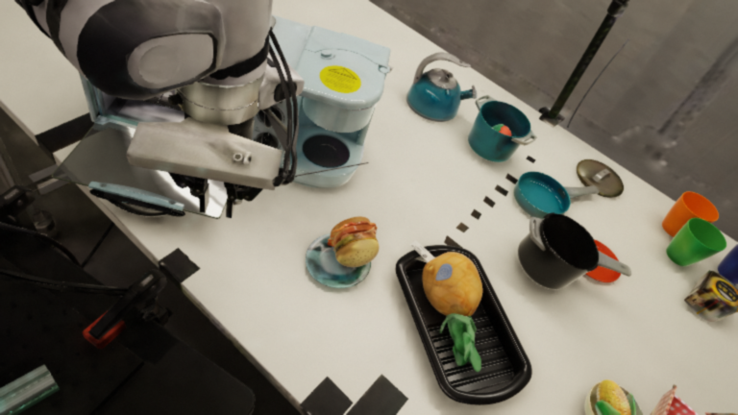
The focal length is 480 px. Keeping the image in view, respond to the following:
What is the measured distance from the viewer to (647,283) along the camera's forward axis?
2.940 feet

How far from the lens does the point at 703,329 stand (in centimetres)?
85.9

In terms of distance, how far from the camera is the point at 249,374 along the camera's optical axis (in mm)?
1367

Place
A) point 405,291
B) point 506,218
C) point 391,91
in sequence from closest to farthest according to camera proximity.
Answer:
point 405,291 → point 506,218 → point 391,91

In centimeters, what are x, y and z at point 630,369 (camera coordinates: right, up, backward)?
(42.2, -26.1, -76.6)

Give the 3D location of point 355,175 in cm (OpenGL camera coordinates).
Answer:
(-2.6, 6.0, -89.2)

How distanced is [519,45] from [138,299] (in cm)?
125.7

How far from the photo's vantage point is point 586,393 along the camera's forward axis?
0.720 meters

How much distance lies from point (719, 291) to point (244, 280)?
0.835 metres

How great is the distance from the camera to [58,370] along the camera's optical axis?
0.538 metres

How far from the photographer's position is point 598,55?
1298 mm

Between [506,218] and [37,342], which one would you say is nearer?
[37,342]

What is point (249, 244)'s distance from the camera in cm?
74.3

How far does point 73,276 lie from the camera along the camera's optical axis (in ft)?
2.047

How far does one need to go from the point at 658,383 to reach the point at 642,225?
0.361 m

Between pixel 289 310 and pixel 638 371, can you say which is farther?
pixel 638 371

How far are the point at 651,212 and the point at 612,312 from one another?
1.078 ft
